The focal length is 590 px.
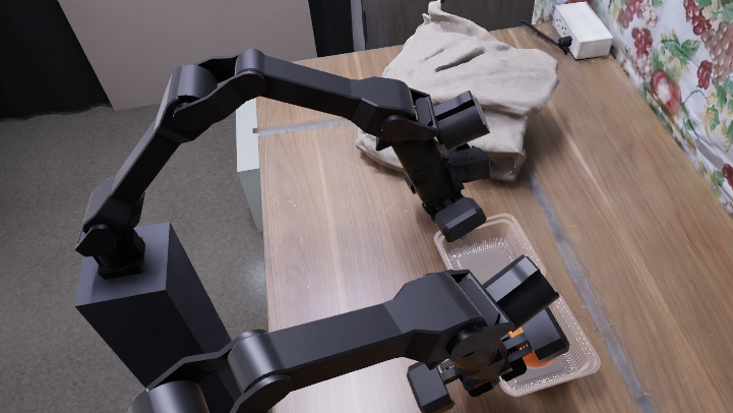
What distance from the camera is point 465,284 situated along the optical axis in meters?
0.59

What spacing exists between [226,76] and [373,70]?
1.771 ft

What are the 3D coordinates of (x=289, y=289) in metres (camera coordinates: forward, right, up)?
(0.905, -0.118, -0.127)

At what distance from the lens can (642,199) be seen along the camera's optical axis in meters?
0.97

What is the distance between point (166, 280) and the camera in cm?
93.6

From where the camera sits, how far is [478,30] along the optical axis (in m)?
1.05

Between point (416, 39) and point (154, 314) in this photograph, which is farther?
point (416, 39)

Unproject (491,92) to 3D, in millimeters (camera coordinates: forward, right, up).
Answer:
(955, 202, 184)

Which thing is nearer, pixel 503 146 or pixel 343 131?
pixel 503 146

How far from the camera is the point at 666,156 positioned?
1.02 meters

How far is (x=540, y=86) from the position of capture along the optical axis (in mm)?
979

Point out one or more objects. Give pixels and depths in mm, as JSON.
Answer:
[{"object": "white box", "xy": [582, 19], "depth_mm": 1226}]

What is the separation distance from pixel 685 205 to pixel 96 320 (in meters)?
0.97

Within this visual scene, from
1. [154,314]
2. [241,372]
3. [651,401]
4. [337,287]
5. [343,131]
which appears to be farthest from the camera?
[343,131]

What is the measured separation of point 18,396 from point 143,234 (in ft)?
3.74

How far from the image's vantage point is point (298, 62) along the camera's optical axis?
1.28m

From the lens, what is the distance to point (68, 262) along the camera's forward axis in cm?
208.5

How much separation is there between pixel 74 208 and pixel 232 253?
0.69m
